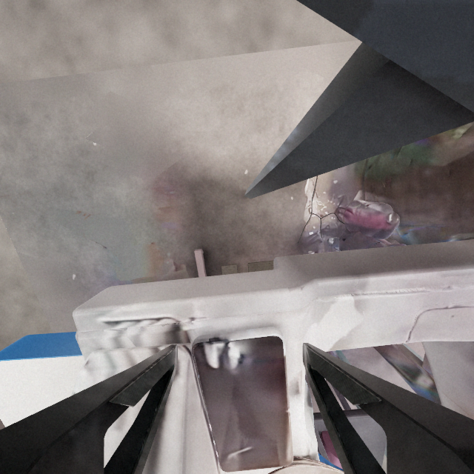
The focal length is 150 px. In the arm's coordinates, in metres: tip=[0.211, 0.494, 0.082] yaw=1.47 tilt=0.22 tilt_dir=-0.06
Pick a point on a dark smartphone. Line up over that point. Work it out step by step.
Dark smartphone: at (244, 401)
Going straight down, the gripper lands at: (240, 341)
Offset right in the picture ≈ 0.004 m
Offset up in the picture ≈ -0.065 m
Picture right, in the arm's axes = (cos(yaw), sin(yaw)) = (cos(1.47), sin(1.47)) = (0.101, 0.995)
Picture up, in the arm's axes = (-sin(yaw), cos(yaw)) = (-0.995, 0.101)
Move = offset right × picture right + offset up × picture up = 0.004 × (0.101, 0.995) + (-0.065) × (-0.995, 0.101) = (0.065, -0.003) m
Goal = tip + move = (0.211, 0.494) + (0.065, -0.003) = (0.276, 0.491) m
Length of the move = √(0.065² + (-0.003)²) = 0.065 m
Already lined up (within 0.02 m)? 0.065 ≥ 0.02, so no
